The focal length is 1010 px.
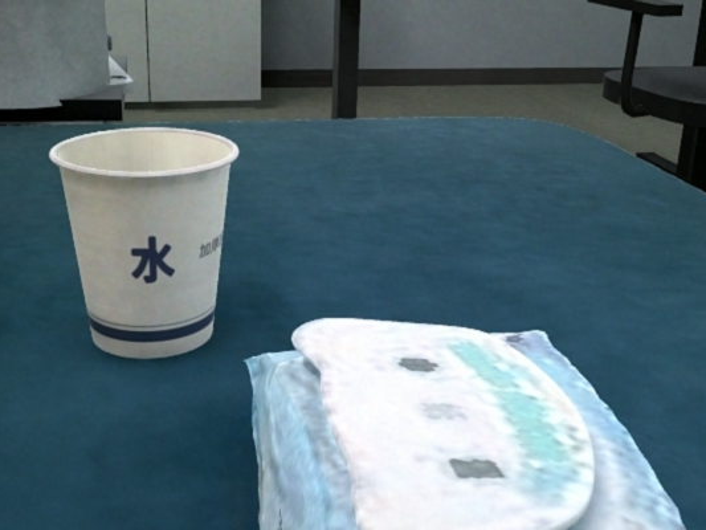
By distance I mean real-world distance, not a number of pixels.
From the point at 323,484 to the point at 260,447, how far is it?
0.08 m

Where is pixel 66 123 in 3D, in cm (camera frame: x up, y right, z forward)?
(11.2, -22.6, 80.6)

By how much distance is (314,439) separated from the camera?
0.938 feet

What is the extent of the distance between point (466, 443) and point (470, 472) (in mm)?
14

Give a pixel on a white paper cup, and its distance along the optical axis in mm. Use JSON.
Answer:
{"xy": [127, 192], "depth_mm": 392}

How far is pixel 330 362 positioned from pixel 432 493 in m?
0.07

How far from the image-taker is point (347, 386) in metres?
0.30

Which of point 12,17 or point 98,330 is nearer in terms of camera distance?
point 98,330

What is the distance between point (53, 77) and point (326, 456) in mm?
608

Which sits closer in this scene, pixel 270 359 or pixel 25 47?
pixel 270 359

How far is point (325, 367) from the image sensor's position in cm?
30.7

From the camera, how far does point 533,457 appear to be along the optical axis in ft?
0.86

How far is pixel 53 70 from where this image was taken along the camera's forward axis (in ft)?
2.63

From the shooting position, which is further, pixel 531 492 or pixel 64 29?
pixel 64 29

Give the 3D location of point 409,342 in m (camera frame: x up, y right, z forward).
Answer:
(-0.025, 0.018, 0.325)

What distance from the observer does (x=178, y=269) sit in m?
0.41

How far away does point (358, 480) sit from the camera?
250mm

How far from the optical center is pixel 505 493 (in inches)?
9.70
